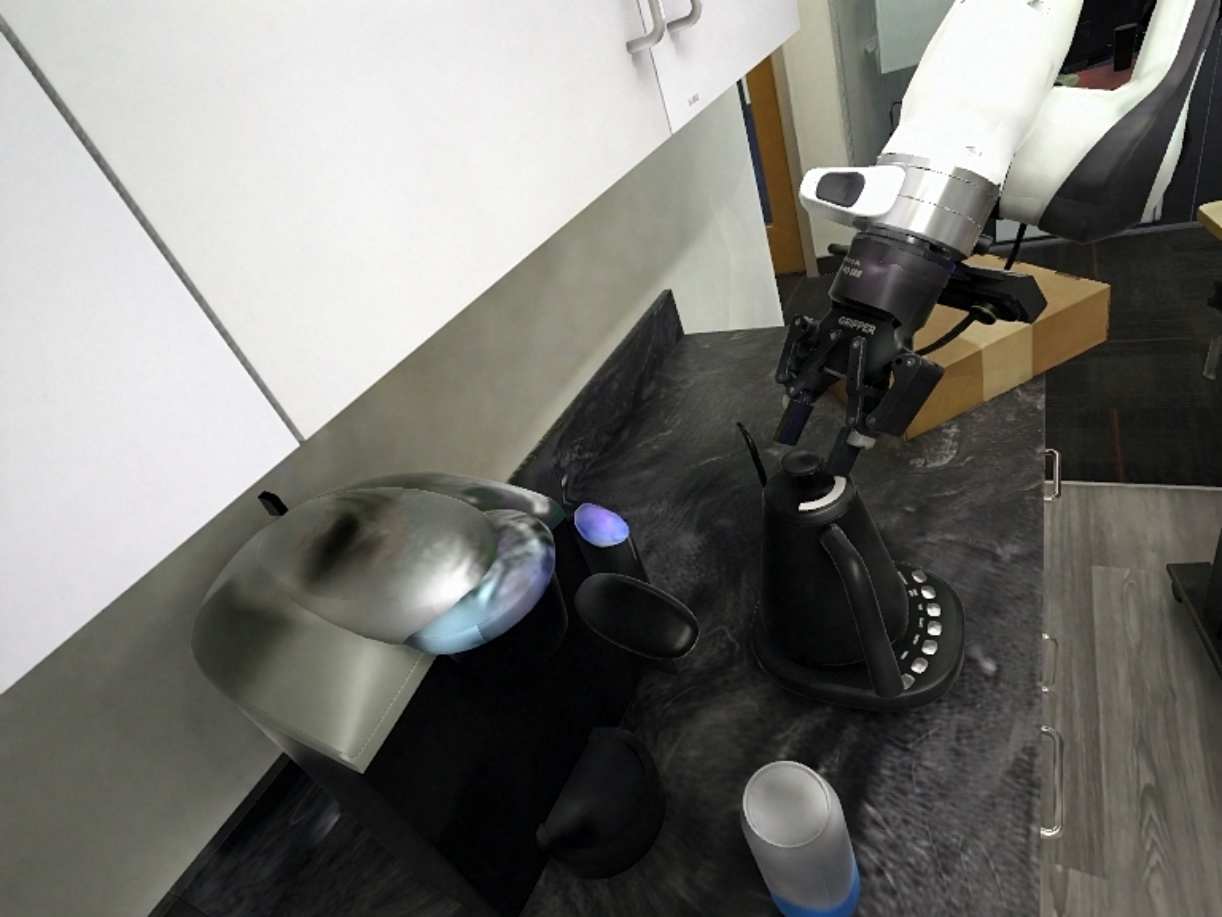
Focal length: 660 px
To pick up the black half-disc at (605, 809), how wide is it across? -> That'd be about 92 mm.
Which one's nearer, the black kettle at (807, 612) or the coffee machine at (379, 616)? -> Pretty sure it's the coffee machine.
